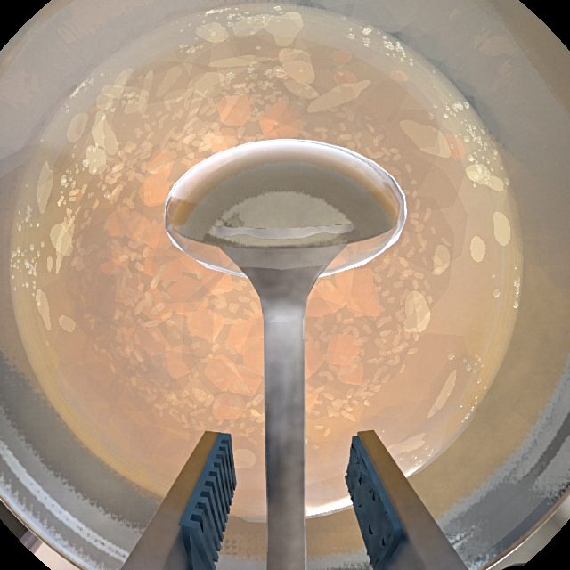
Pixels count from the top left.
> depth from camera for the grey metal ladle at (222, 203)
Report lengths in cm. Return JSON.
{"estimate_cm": 6.4}
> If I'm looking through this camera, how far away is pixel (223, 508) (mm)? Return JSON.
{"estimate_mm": 52}
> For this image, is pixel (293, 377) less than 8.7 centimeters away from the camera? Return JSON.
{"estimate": true}
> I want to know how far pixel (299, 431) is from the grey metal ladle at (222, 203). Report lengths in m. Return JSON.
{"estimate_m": 0.068}
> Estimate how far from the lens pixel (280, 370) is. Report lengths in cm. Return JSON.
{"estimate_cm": 6.9}
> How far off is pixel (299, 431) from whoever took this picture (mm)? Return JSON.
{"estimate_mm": 66}
